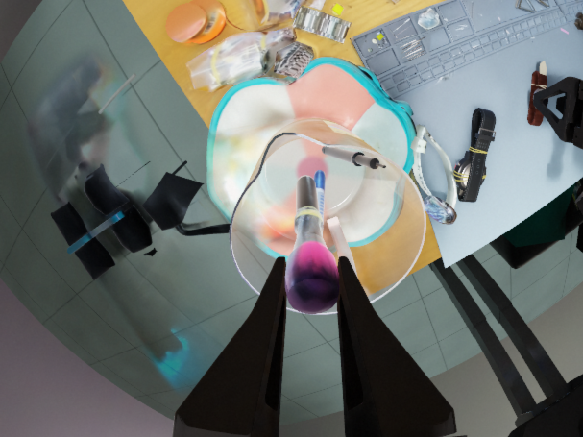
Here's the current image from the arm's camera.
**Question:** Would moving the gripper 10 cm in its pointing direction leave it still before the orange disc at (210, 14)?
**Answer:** yes

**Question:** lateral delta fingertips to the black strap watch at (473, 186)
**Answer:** 19.2 cm right

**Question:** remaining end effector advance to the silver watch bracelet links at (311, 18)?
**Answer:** about 22.2 cm

